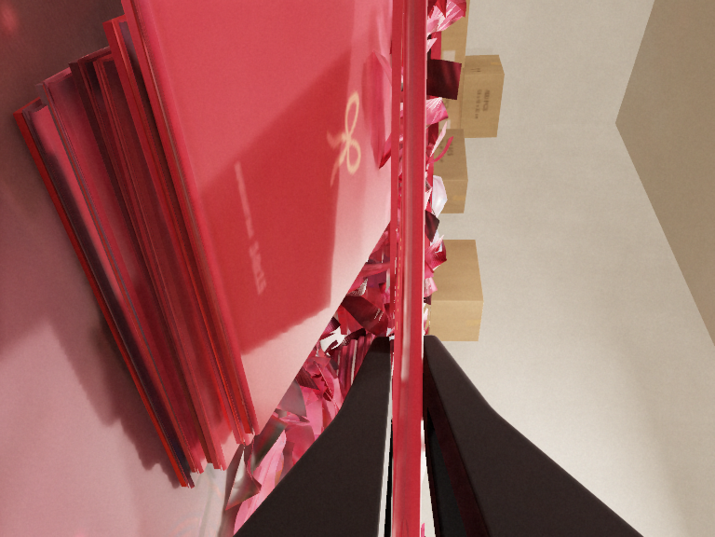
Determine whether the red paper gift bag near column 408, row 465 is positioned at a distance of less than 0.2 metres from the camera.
yes
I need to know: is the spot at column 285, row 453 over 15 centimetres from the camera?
yes
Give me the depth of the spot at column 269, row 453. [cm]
approximately 28.9 centimetres
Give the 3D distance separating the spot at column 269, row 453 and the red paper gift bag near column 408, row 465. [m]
approximately 0.179 metres
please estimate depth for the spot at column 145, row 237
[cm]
approximately 14.1 centimetres
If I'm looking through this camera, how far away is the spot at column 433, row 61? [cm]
approximately 36.3 centimetres
